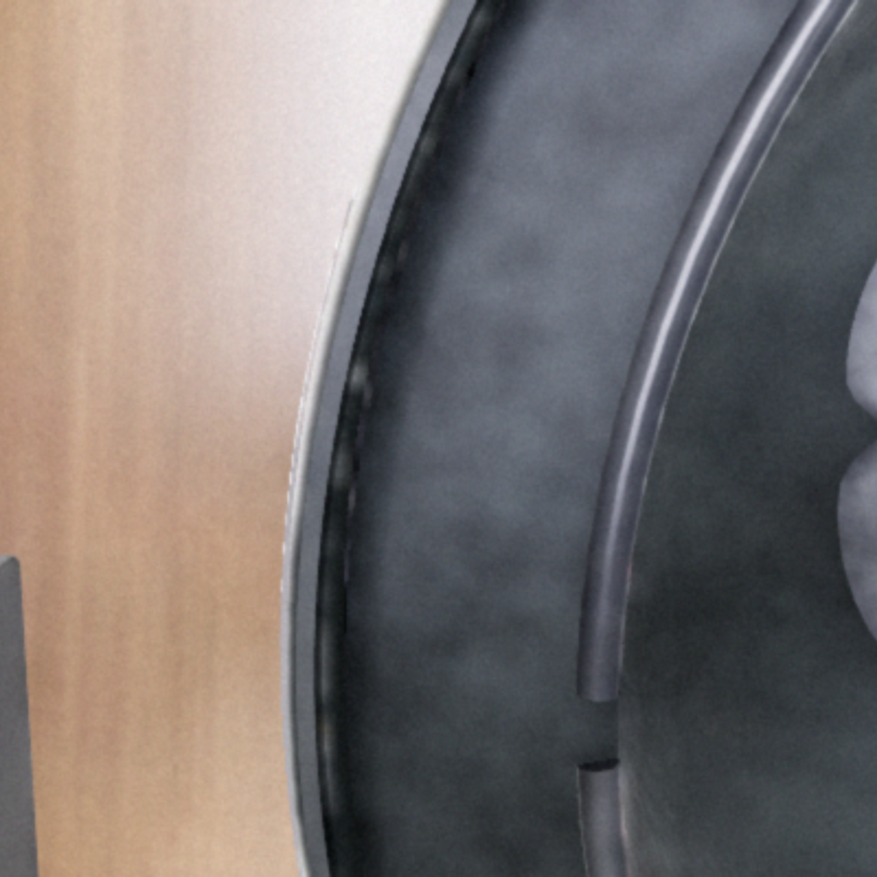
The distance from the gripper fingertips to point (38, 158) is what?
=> 16.3 centimetres
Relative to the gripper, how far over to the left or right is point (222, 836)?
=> left by 5.2 centimetres
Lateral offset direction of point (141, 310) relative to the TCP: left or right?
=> left
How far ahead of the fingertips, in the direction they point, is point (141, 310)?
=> 13.1 centimetres
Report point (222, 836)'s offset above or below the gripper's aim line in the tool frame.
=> down by 7.7 centimetres
